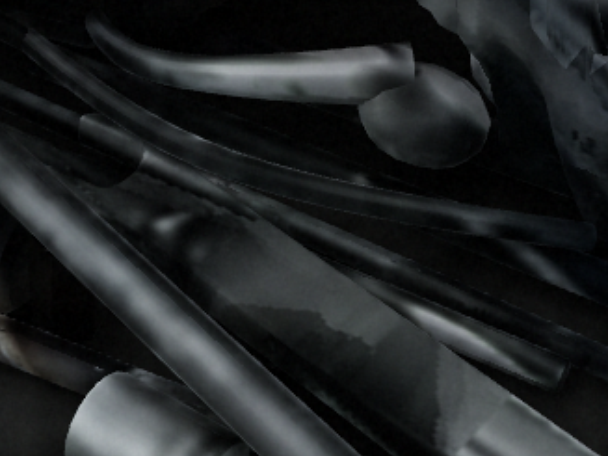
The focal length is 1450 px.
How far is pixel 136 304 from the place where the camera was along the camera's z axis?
201 millimetres

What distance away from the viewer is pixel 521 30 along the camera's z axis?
226 millimetres

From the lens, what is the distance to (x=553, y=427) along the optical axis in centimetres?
21.3

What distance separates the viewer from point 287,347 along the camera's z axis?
0.219 metres

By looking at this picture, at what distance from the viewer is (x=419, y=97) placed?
0.249 metres

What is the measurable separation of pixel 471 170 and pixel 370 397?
70 millimetres

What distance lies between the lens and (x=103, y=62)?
284 millimetres

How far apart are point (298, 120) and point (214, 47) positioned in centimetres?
2.1

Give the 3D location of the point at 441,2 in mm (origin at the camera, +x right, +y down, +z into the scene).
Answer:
(22, -36, 233)

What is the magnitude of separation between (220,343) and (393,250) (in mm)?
65

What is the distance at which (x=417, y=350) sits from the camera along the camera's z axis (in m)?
0.220

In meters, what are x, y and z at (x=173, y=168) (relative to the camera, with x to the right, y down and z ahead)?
(-0.022, -0.010, 0.243)

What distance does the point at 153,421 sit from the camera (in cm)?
20.3

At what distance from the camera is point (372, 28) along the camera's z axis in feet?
0.979

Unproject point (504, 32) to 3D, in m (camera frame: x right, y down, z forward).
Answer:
(0.031, -0.030, 0.229)
